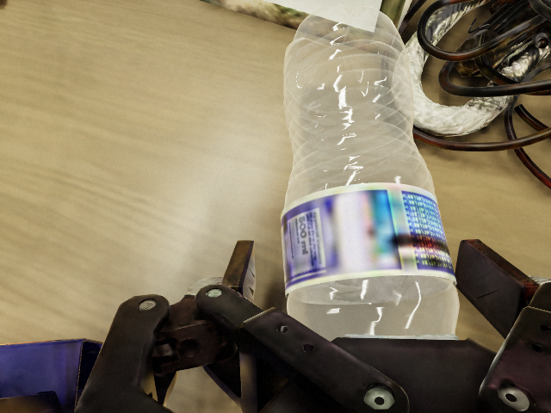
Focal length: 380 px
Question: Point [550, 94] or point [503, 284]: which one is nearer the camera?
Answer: point [503, 284]

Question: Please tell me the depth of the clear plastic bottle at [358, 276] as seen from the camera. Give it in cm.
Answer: about 12.3cm

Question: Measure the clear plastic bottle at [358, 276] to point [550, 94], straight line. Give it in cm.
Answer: about 16.8cm

